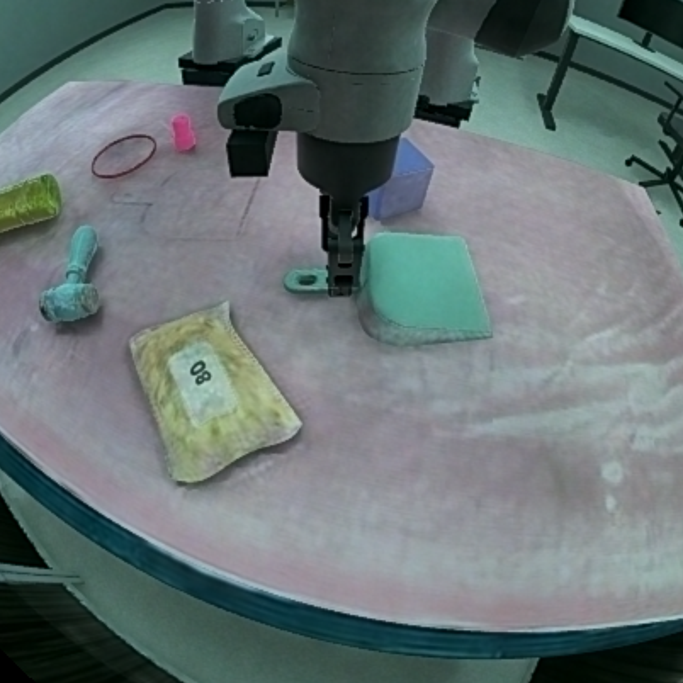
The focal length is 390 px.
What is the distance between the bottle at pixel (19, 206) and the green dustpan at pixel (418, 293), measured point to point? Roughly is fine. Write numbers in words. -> fifty-three centimetres
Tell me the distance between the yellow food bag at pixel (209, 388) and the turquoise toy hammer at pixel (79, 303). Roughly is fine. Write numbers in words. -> eighteen centimetres
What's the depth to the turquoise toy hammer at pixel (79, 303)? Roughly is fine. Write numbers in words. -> thirty-three centimetres
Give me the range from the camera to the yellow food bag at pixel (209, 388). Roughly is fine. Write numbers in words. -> thirty-one centimetres
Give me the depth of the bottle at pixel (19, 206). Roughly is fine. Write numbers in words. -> thirty-eight centimetres
